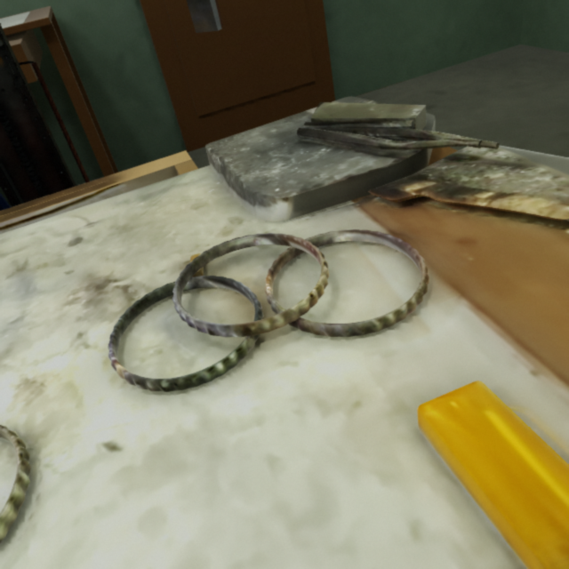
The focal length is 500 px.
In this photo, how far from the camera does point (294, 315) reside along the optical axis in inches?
7.30

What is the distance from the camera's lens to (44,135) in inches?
41.62

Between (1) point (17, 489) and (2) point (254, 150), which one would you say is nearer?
(1) point (17, 489)

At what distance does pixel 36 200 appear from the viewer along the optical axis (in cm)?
50.5

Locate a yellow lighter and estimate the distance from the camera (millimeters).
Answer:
(523, 475), 119 millimeters

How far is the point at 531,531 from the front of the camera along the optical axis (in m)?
0.11

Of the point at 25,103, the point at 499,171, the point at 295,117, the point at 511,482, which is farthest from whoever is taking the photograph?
the point at 25,103

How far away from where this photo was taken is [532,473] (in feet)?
0.39

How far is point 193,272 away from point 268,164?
98mm

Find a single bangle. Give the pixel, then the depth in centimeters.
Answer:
(22, 473), 15.6 centimeters

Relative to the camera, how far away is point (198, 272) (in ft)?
0.76

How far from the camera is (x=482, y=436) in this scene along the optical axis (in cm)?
12.9

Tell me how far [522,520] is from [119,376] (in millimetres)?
137

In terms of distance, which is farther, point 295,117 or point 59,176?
point 59,176

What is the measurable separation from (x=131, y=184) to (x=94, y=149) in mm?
1594

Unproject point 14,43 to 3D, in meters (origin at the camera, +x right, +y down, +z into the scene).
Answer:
(-0.839, -0.750, 1.567)

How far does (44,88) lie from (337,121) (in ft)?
3.30

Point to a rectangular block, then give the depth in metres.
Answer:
[347,114], 0.303 metres

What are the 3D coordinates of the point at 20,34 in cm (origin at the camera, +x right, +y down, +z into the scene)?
(-91.9, -87.3, 175.9)

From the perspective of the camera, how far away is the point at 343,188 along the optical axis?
261mm
